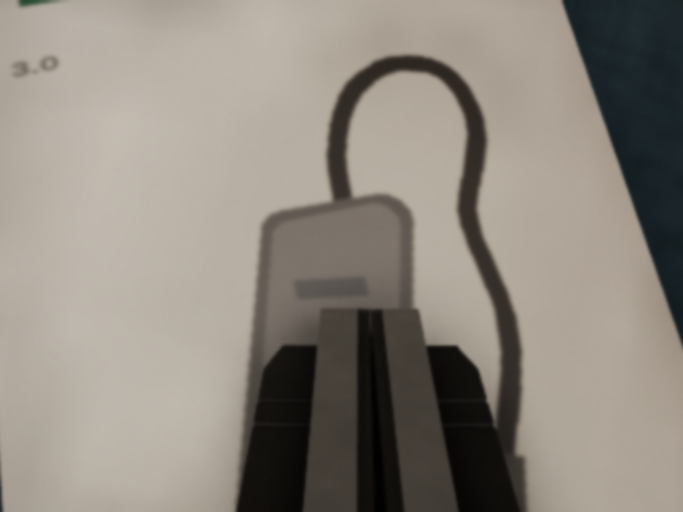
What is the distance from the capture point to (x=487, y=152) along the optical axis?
0.115 m

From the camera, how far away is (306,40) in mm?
122

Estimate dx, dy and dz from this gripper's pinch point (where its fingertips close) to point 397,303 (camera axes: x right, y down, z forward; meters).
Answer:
(0.005, -0.011, 0.016)

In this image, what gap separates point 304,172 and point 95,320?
0.043 m

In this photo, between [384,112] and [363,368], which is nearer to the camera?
[363,368]

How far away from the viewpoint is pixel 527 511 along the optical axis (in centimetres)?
9.9

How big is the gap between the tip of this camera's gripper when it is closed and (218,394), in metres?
0.027

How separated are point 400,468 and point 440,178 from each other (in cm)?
6.1

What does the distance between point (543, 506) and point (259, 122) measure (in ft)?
0.256

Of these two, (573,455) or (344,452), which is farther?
(573,455)

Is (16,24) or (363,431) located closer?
(363,431)

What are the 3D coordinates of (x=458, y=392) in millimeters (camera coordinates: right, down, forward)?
(14, 17, 81)

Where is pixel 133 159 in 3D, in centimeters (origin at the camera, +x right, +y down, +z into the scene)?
(-3.6, -1.7, 11.6)

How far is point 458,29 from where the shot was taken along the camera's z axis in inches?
4.81

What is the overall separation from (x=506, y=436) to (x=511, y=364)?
11 millimetres

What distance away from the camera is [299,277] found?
0.109m

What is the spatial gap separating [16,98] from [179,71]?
0.096ft

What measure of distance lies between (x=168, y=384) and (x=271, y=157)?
42 millimetres

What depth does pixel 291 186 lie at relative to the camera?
0.114 m

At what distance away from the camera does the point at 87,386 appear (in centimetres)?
10.5

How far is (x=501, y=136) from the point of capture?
11.6 cm

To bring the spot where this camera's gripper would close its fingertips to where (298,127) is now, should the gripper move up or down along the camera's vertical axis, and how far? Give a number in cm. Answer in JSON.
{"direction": "up", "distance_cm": 4.1}

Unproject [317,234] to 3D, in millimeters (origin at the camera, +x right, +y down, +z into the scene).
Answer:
(-4, -4, 111)

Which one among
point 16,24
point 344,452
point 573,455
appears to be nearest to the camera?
point 344,452

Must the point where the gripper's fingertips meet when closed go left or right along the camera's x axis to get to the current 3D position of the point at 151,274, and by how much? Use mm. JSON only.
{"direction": "left", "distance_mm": 35}

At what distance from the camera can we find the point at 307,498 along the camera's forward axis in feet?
0.204

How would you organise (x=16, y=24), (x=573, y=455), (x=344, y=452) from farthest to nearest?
1. (x=16, y=24)
2. (x=573, y=455)
3. (x=344, y=452)
